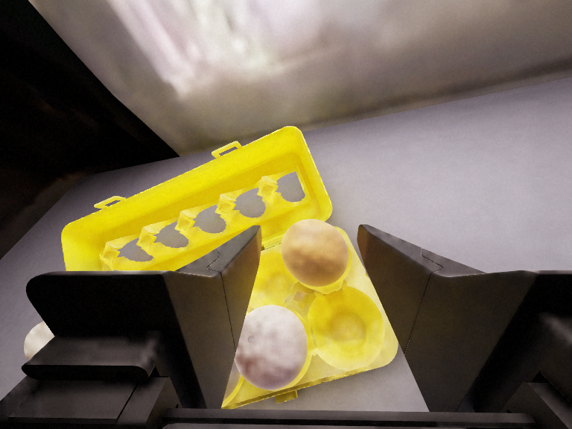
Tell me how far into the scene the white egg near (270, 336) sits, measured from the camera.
Its depth is about 10.1 cm.
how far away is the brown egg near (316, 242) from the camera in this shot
About 11.9 cm.
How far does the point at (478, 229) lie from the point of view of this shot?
Roughly 15.3 cm.
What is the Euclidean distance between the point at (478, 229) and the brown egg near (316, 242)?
Best guess: 12.9 cm.
